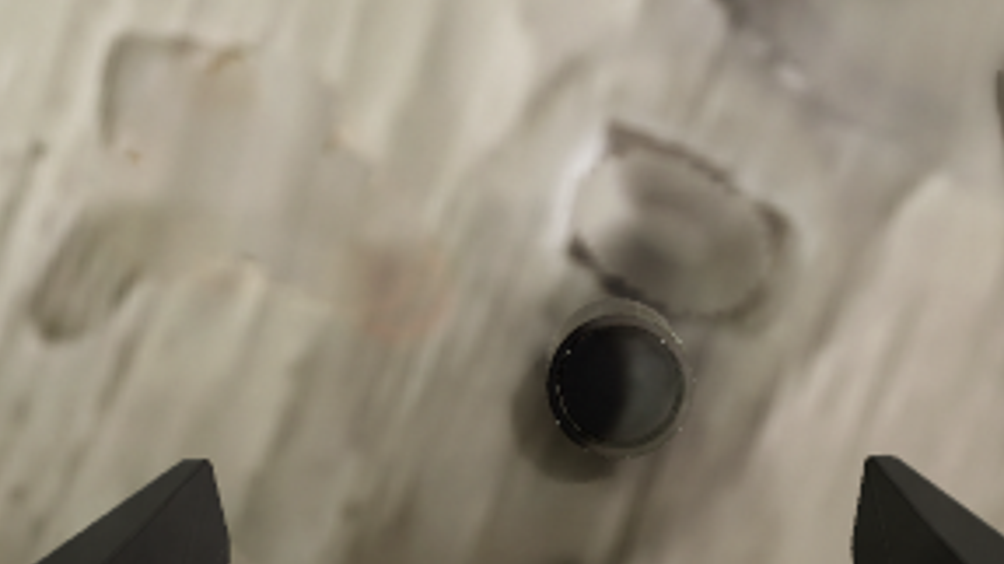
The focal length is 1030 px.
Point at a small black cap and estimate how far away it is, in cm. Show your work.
Pixel: (596, 394)
Opposite edges: (581, 308), (652, 451)
Size in the image = sqrt((652 - 581)**2 + (451 - 308)**2) = 160 px
Actual size ~ 2.6 cm
Depth = focal length * actual size / size in the image = 1030 * 2.6 / 160 = 16.7 cm
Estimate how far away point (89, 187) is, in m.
0.191
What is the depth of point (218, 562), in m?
0.111
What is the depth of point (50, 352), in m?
0.193
